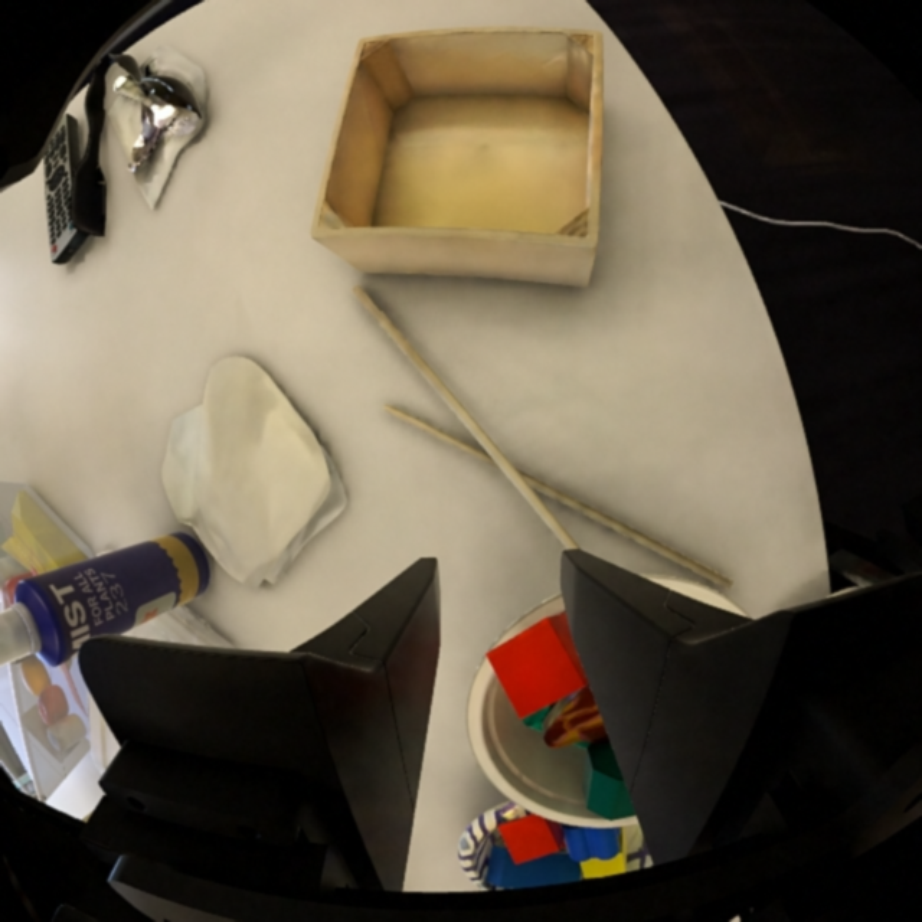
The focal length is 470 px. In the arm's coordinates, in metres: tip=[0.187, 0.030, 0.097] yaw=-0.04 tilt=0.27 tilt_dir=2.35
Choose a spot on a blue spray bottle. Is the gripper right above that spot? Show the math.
Blue spray bottle: at (127, 584)
Going straight down, the gripper lands at: (530, 487)
Error right in the image ≈ -0.224 m
Error up in the image ≈ -0.044 m
Image right, in the arm's axes = (cos(yaw), sin(yaw)) = (cos(-0.04), sin(-0.04)) = (0.999, -0.040)
Image up, in the arm's axes = (-sin(yaw), cos(yaw)) = (0.040, 0.999)
Move = error right × image right + error up × image up = -0.224 × (0.999, -0.040) + (-0.044) × (0.040, 0.999) = (-0.226, -0.035) m
Goal = tip + move = (0.187, 0.030) + (-0.226, -0.035) = (-0.039, -0.005) m
Length of the move = √((-0.226)² + (-0.035)²) = 0.229 m
Lined up (within 0.02 m)? 0.229 ≥ 0.02, so no
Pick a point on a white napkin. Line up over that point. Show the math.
White napkin: at (242, 434)
Going straight down, the gripper lands at: (530, 487)
Error right in the image ≈ -0.172 m
Error up in the image ≈ 0.037 m
Image right, in the arm's axes = (cos(yaw), sin(yaw)) = (cos(-0.04), sin(-0.04)) = (0.999, -0.040)
Image up, in the arm's axes = (-sin(yaw), cos(yaw)) = (0.040, 0.999)
Move = error right × image right + error up × image up = -0.172 × (0.999, -0.040) + 0.037 × (0.040, 0.999) = (-0.170, 0.044) m
Goal = tip + move = (0.187, 0.030) + (-0.170, 0.044) = (0.017, 0.074) m
Length of the move = √((-0.170)² + 0.044²) = 0.176 m
Lined up already (within 0.02 m)? 0.176 ≥ 0.02, so no
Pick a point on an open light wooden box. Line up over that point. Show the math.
Open light wooden box: at (500, 163)
Going straight down, the gripper lands at: (530, 487)
Error right in the image ≈ -0.005 m
Error up in the image ≈ 0.186 m
Image right, in the arm's axes = (cos(yaw), sin(yaw)) = (cos(-0.04), sin(-0.04)) = (0.999, -0.040)
Image up, in the arm's axes = (-sin(yaw), cos(yaw)) = (0.040, 0.999)
Move = error right × image right + error up × image up = -0.005 × (0.999, -0.040) + 0.186 × (0.040, 0.999) = (0.002, 0.186) m
Goal = tip + move = (0.187, 0.030) + (0.002, 0.186) = (0.189, 0.216) m
Length of the move = √(0.002² + 0.186²) = 0.186 m
Lined up already (within 0.02 m)? 0.186 ≥ 0.02, so no
